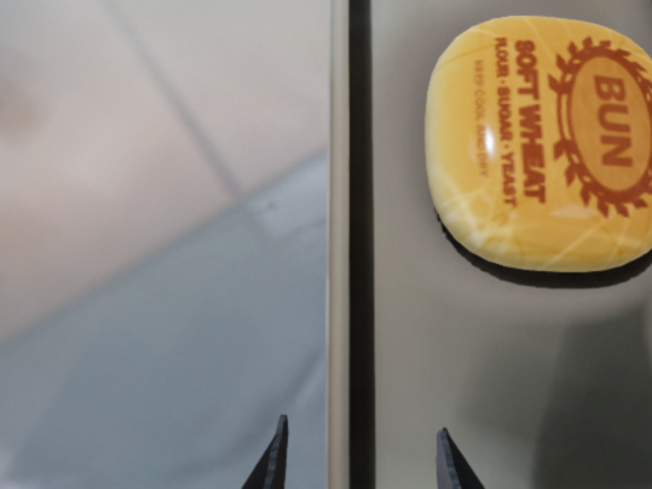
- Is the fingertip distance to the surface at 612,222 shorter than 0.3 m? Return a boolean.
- True
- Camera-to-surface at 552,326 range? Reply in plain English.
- In this image, the depth of the surface at 552,326 is roughly 0.265 m.
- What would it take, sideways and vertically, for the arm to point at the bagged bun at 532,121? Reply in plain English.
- Pointing the fingers straight at the bagged bun at 532,121 calls for a shift of 0.058 m to the right and 0.047 m up.
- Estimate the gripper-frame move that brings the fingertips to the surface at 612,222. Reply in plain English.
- Measured from the fingertips in gripper coordinates, the surface at 612,222 lies 0.085 m to the right, 0.015 m up and 0.095 m forward.
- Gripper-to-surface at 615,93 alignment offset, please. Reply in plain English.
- The lateral and vertical move bringing the gripper in line with the surface at 615,93 is 0.089 m to the right and 0.055 m up.
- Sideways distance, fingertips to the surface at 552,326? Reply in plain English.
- To be in line with the surface at 552,326, the fingertips should slide 0.070 m to the right.
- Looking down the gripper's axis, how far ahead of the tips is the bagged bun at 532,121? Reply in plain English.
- In the gripper's forward direction, the gap from the tips to the bagged bun at 532,121 measures 0.106 m.
